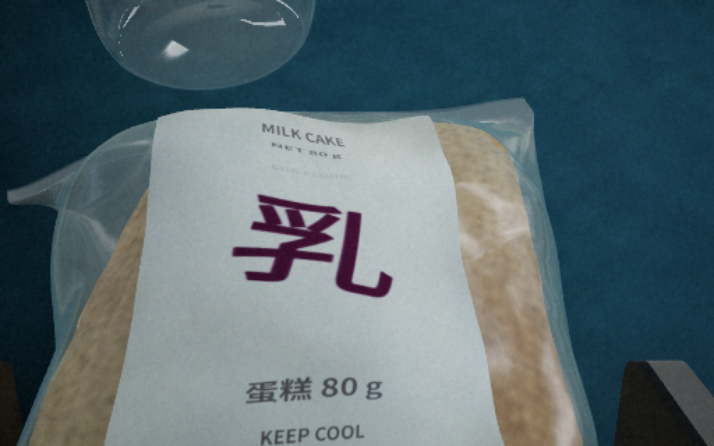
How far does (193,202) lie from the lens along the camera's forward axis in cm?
11.5

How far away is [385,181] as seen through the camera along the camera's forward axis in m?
0.123

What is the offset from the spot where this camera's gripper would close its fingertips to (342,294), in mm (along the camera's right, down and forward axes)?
(3, -16, -13)

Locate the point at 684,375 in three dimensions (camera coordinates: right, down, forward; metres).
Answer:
(0.042, 0.020, 0.101)

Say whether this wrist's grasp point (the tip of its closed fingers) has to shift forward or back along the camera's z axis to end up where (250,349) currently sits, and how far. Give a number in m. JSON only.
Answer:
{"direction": "back", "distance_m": 0.019}

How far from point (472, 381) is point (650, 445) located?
0.94 inches

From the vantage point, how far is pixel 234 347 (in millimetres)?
98

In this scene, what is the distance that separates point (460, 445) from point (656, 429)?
25 millimetres

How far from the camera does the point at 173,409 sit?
0.093 metres

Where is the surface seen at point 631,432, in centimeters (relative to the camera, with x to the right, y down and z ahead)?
(3.7, 2.9, 10.7)

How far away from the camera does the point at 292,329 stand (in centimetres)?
9.9

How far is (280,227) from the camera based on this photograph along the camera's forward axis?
4.43 inches

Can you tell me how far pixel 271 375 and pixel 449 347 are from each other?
0.077 ft

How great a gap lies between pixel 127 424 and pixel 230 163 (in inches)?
1.72

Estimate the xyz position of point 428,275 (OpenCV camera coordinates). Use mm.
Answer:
(10, 7, 110)

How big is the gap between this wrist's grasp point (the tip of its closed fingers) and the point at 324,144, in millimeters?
41

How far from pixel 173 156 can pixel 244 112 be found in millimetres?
18

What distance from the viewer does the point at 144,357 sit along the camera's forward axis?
9.9 cm

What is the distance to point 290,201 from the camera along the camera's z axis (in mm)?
117

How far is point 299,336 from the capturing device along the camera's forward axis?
99 mm

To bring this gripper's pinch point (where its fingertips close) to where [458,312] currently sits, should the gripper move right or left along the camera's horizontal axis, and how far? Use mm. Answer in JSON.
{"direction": "right", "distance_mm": 19}

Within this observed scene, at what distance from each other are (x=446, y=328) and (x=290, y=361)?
0.022 meters
